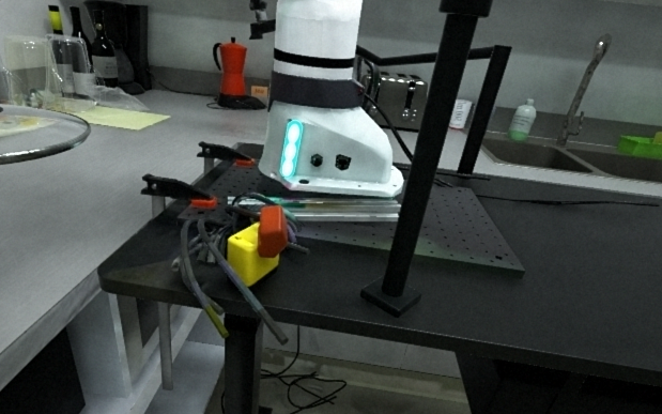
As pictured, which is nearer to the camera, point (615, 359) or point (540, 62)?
point (615, 359)

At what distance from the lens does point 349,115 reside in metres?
0.55

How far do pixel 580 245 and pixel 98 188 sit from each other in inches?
33.33

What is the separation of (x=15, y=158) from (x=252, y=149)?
528mm

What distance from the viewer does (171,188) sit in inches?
21.71

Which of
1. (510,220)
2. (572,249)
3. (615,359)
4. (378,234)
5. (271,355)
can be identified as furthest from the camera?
(271,355)

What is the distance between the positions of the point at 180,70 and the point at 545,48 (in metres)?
1.47

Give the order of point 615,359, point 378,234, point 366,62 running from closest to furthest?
1. point 615,359
2. point 378,234
3. point 366,62

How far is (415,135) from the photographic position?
4.910 ft

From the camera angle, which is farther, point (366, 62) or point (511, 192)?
point (366, 62)

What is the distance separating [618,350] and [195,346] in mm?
1392

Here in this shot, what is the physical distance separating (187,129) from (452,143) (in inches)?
35.28

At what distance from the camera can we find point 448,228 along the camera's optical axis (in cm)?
59.7

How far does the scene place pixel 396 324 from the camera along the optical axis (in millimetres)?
391

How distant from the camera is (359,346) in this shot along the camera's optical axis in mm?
1459

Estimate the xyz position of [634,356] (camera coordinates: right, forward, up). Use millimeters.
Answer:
(297, 396, -149)

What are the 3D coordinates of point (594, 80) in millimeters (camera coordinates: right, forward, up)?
(1020, 1662, 483)

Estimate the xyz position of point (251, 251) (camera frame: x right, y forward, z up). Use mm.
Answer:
(-80, 383, -46)

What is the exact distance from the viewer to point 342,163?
22.09 inches

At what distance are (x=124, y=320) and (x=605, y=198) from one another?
100.0 centimetres

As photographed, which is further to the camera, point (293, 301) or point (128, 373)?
point (128, 373)

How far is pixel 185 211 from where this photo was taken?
53.8 centimetres

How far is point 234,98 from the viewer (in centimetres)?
153.8
